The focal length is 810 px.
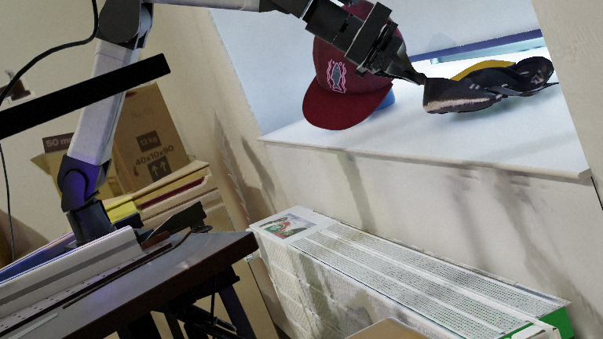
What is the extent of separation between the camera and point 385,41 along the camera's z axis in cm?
120.9

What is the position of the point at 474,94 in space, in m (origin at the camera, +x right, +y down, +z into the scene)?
(0.246, -0.107, 1.153)

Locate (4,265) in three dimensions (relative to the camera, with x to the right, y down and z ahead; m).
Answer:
(-1.023, 0.331, 2.789)

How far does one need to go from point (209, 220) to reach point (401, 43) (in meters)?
1.071

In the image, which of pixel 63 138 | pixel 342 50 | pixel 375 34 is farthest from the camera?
pixel 63 138

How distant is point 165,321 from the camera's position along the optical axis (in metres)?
2.130

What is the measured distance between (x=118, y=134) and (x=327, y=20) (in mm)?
1133

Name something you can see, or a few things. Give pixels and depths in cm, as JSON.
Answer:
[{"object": "black cap", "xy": [456, 93], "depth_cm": 116.9}]

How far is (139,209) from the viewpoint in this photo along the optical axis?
6.919 ft

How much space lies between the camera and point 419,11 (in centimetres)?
173.4

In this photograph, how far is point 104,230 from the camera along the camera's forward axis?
4.326 feet

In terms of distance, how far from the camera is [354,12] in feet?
5.150

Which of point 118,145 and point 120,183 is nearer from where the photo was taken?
point 118,145

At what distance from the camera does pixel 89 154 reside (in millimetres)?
1280

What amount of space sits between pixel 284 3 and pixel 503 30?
1.687ft

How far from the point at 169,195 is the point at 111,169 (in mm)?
631

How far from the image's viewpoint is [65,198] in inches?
50.70
